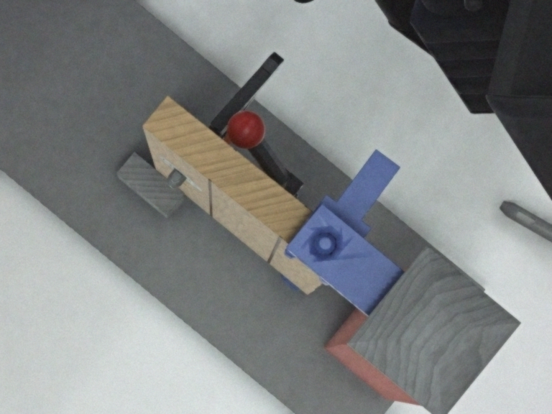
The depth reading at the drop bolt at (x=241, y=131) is 83 cm.
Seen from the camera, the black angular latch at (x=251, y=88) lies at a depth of 88 cm.
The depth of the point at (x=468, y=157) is 102 cm.
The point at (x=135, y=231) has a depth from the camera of 101 cm.
